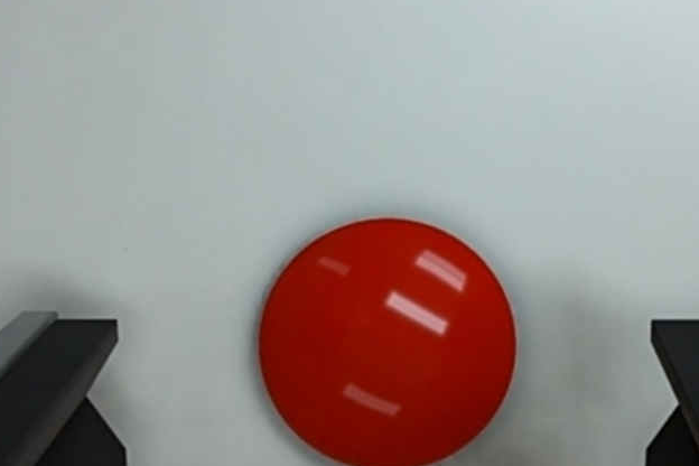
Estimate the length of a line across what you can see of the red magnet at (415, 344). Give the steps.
Physical size ≈ 3.9 cm
Edge pixels: (259, 344), (516, 344)
Apparent size = 516 − 259 = 257 px
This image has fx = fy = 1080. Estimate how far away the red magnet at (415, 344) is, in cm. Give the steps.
Distance = focal length × physical size ÷ apparent size = 1080 × 3.9 ÷ 257 = 16.4 cm
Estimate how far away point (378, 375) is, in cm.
15.8
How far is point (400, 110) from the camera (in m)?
0.165
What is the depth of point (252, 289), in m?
0.167
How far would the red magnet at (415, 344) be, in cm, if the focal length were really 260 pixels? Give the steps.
Distance = focal length × physical size ÷ apparent size = 260 × 3.9 ÷ 257 = 3.9 cm
